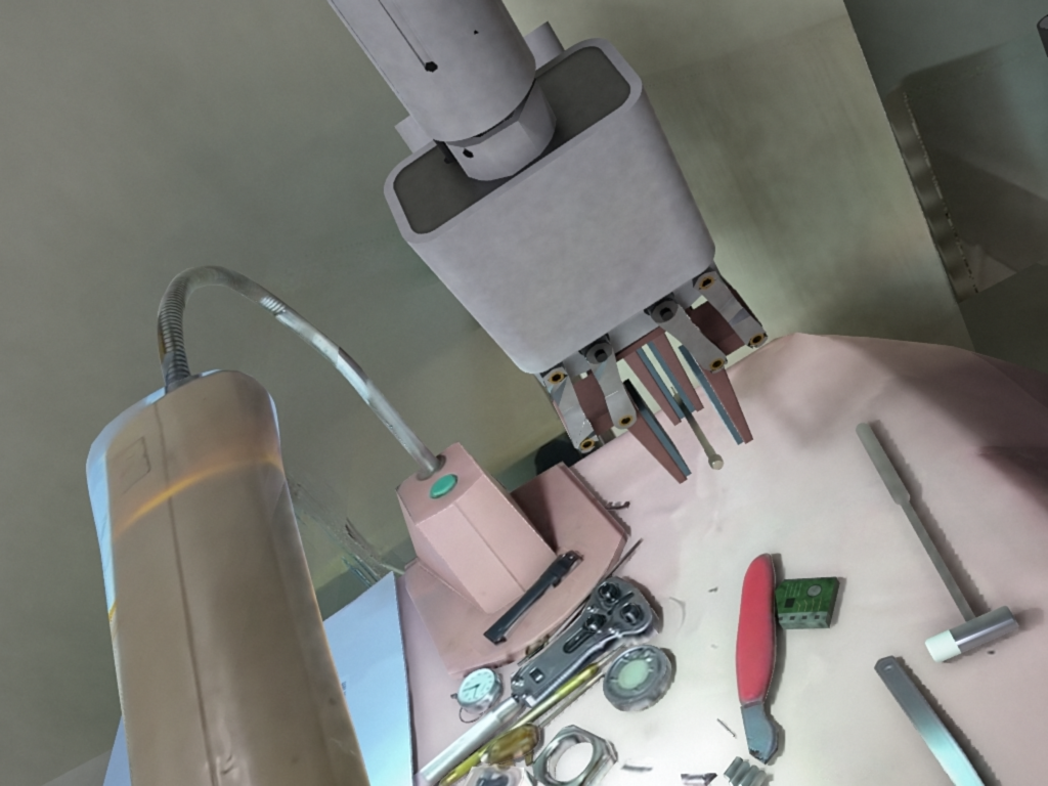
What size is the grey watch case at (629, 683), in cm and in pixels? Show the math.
Physical span ≈ 3.3 cm
Endpoints: (608, 701), (665, 654)
Span in pixels = sqrt((665 - 608)^2 + (701 - 654)^2) = 74 px
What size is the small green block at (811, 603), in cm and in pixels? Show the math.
Physical span ≈ 2.5 cm
Endpoints: (776, 605), (834, 602)
Span in pixels = sqrt((834 - 776)^2 + (605 - 602)^2) = 58 px
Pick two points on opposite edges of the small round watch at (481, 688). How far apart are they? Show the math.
Physical span ≈ 2.4 cm
Endpoints: (462, 708), (497, 673)
Span in pixels = sqrt((497 - 462)^2 + (708 - 673)^2) = 49 px
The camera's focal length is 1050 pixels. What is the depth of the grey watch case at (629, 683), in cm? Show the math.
Distance from the camera = focal length * physical span / span in pixels = 1050 * 3.3 / 74 = 46.8 cm
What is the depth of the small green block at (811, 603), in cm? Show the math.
Distance from the camera = focal length * physical span / span in pixels = 1050 * 2.5 / 58 = 45.3 cm
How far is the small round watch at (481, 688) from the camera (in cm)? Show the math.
Distance from the camera = focal length * physical span / span in pixels = 1050 * 2.4 / 49 = 51.4 cm
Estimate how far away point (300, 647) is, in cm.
27.1
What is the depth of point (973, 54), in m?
0.996
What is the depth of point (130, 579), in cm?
31.9
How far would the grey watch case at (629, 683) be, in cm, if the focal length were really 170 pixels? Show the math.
Distance from the camera = focal length * physical span / span in pixels = 170 * 3.3 / 74 = 7.6 cm
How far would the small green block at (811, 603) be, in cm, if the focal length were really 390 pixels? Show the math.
Distance from the camera = focal length * physical span / span in pixels = 390 * 2.5 / 58 = 16.8 cm
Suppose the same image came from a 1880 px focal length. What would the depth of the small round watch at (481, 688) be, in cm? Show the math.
Distance from the camera = focal length * physical span / span in pixels = 1880 * 2.4 / 49 = 92.1 cm
